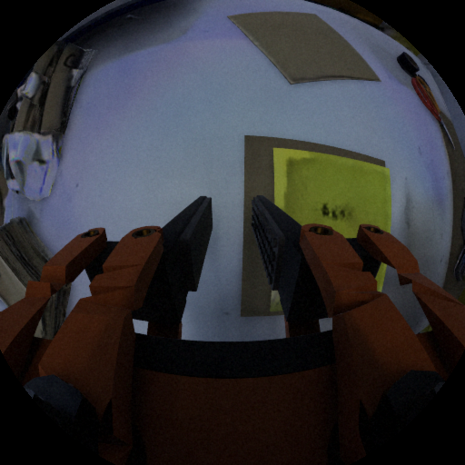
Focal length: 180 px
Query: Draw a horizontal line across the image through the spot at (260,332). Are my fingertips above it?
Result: yes
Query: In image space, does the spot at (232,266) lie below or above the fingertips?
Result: below
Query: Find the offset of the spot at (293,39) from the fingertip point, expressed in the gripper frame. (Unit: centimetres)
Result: 9.3 cm right, 24.4 cm up, 13.4 cm forward
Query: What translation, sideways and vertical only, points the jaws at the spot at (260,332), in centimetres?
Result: 3.3 cm right, 15.1 cm down
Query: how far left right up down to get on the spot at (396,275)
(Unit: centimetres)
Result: 24.6 cm right, 9.8 cm down
